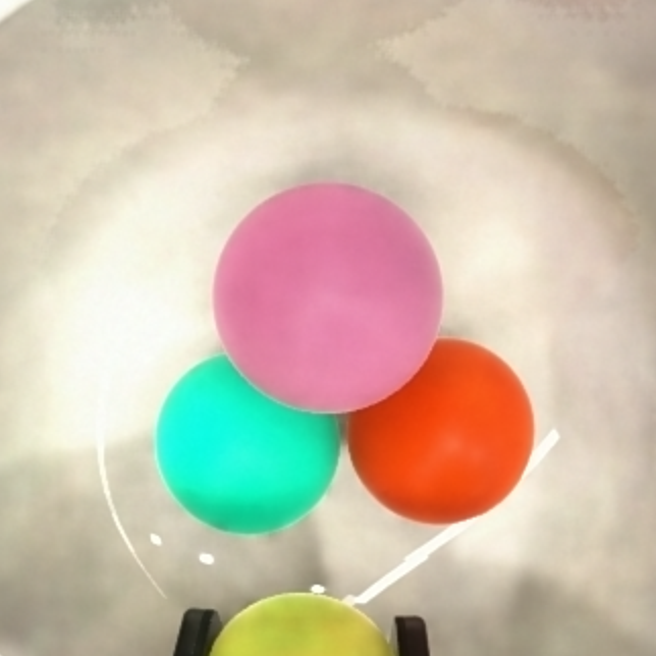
Which one is more distant from the lens: the point at column 51, row 465 or the point at column 404, row 337?
Answer:
point at column 51, row 465
Depth estimate for the point at column 347, row 251, please. In cm, please.
Answer:
6.7
In terms of depth, which comes first from the camera: the point at column 288, row 133 or the point at column 60, row 597?
Answer:
point at column 288, row 133
